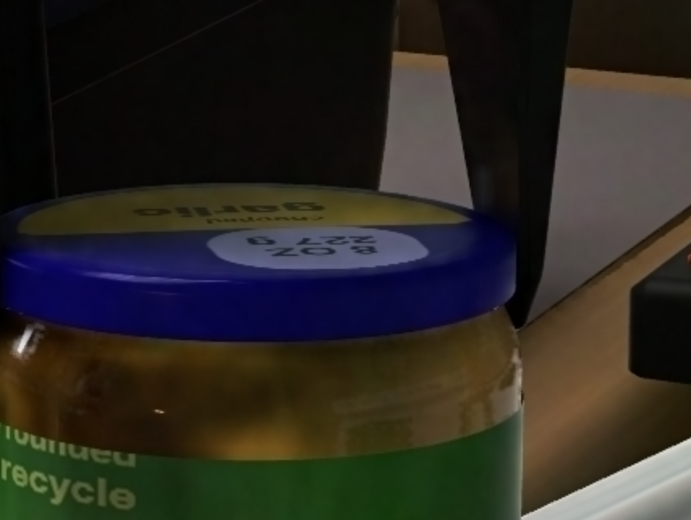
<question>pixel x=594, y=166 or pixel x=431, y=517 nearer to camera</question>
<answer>Pixel x=431, y=517.</answer>
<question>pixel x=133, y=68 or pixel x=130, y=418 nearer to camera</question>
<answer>Pixel x=130, y=418.</answer>
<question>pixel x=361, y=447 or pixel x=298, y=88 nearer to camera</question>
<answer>Pixel x=361, y=447.</answer>
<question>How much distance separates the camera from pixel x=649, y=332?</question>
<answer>126.8 cm.</answer>
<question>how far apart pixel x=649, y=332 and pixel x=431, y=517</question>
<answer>87.2 cm.</answer>
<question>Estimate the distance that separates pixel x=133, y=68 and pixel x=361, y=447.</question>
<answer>69.0 cm.</answer>
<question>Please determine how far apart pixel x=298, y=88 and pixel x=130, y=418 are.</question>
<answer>81.9 cm.</answer>
